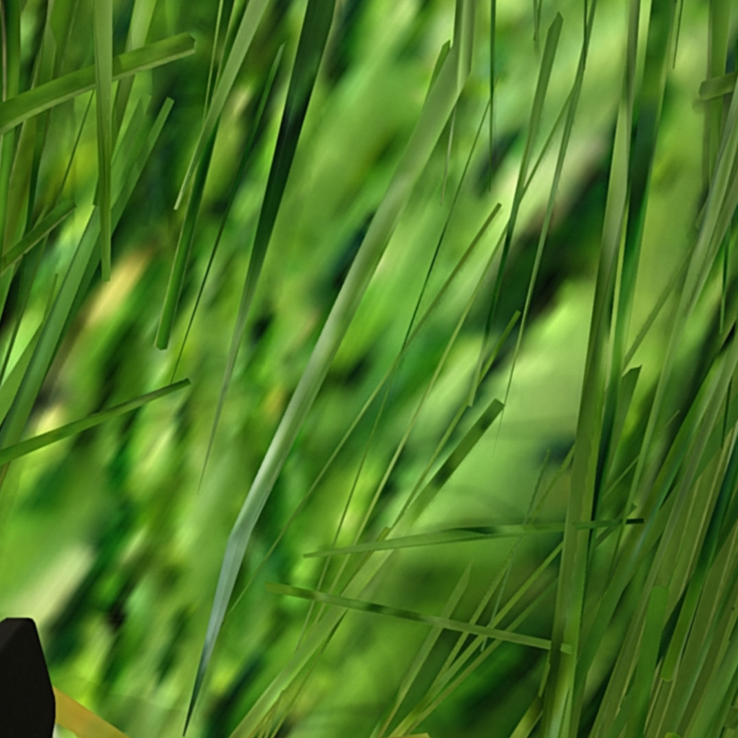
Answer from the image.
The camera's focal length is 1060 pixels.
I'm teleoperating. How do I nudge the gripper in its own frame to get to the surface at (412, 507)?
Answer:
Right: 6 mm; down: 121 mm; forward: 166 mm
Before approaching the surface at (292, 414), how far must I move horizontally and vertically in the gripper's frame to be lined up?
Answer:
Left: 29 mm; down: 93 mm
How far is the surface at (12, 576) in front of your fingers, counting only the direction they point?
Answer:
Roughly 148 mm
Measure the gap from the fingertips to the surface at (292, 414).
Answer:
Roughly 198 mm
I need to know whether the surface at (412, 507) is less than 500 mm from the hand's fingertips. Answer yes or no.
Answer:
Yes
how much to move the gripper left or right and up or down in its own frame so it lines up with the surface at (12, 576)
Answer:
Left: 109 mm; down: 133 mm
